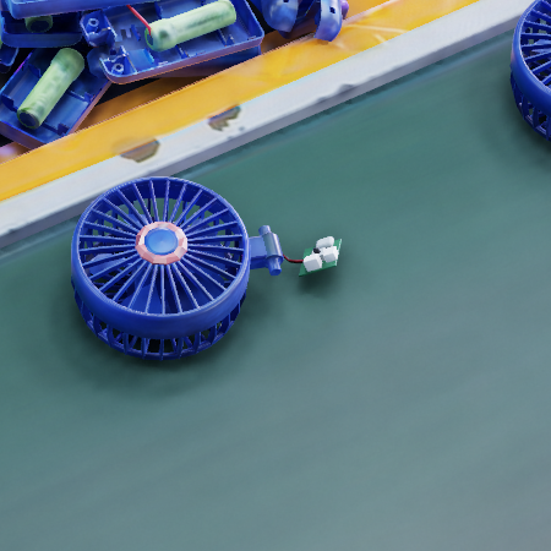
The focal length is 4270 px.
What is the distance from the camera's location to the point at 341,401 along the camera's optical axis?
2086 millimetres

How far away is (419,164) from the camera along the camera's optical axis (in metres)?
2.179

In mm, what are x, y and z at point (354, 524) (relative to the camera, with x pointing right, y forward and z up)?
(38, 2044, -119)

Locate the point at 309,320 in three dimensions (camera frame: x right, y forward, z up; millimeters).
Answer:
(17, 2113, -22)

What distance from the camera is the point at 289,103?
2.181 m

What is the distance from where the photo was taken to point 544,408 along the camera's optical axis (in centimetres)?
209.6

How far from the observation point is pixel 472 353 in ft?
6.927

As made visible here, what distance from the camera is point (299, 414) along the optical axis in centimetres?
207.9

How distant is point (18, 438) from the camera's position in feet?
6.737

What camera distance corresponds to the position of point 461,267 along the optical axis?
2142 mm

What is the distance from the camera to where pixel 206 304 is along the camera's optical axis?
2.058 m

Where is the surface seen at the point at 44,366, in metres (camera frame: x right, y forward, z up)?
(-0.112, 2.080, -0.044)
